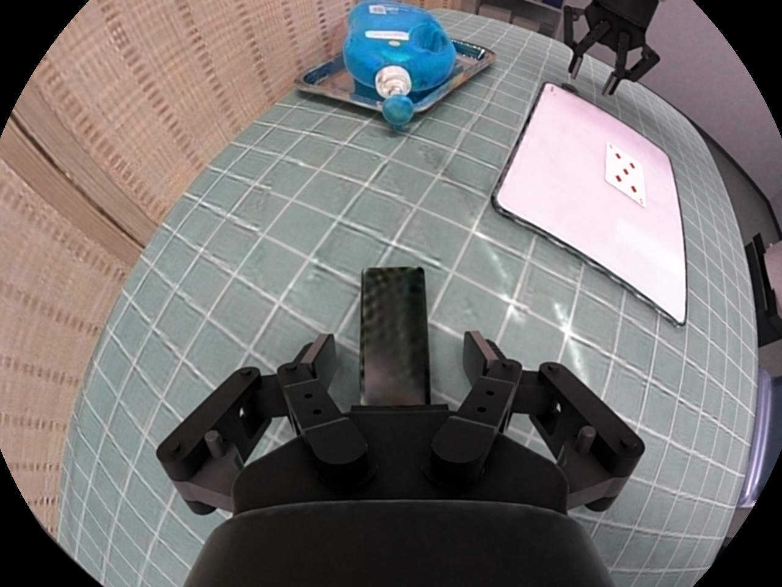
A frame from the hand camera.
How far left or right of the fingertips is the blue detergent bottle seen at (402, 62) in millimeters? Answer in a sentence.
The lateral move that lines the hand up with the blue detergent bottle seen at (402, 62) is 3 millimetres right.

Tell me how much farther the gripper must advance to line up with the whiteboard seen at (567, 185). Use millimeters. Answer in a sentence.
In the pointing direction, the distance still to close between the jaws and the whiteboard is 100 millimetres.

Please state the horizontal and vertical adjustment that aligns the gripper's axis with the playing card. Use millimeters. Answer in a sentence.
Depth aside, aligning with the playing card needs a move of 250 millimetres right and 152 millimetres up.

